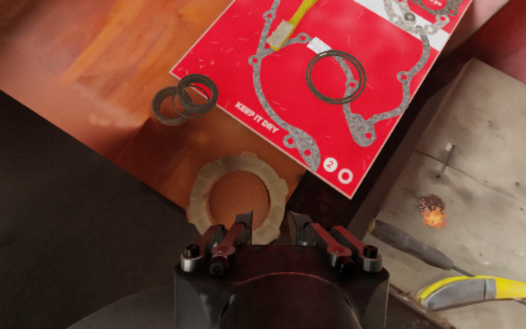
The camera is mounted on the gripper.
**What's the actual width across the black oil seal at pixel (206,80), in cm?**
Maybe 4.0 cm.

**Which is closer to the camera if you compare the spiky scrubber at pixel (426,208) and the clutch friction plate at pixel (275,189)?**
The clutch friction plate is closer.

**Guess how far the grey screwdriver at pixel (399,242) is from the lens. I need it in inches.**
It's about 12.4 in away.

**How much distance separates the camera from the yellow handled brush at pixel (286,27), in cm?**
The camera is 29.5 cm from the yellow handled brush at pixel (286,27).

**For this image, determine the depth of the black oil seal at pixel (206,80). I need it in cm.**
It's about 27.7 cm away.

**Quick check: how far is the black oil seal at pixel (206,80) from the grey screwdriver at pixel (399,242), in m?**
About 0.281 m.

